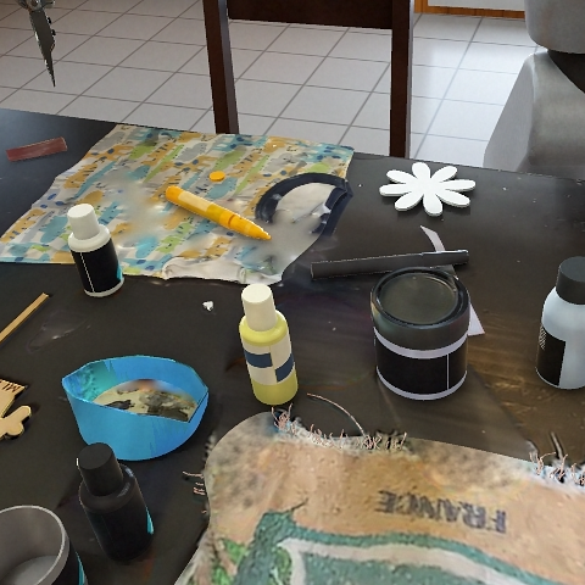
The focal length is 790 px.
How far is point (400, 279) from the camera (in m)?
0.594
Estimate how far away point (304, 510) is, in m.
0.523
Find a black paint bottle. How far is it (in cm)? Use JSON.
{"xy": [115, 511], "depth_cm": 46.7}
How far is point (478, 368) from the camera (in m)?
0.622
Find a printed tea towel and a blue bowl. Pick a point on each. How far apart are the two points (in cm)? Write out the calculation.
Printed tea towel: at (555, 523), depth ≈ 50.9 cm
Blue bowl: at (111, 411), depth ≈ 54.7 cm
Offset in the image plane ≈ 30.5 cm
Depth offset = 54.7 - 50.9 = 3.8 cm
Distance = sqrt(offset in the image plane^2 + depth offset^2) = sqrt(30.5^2 + 3.8^2) = 30.7 cm
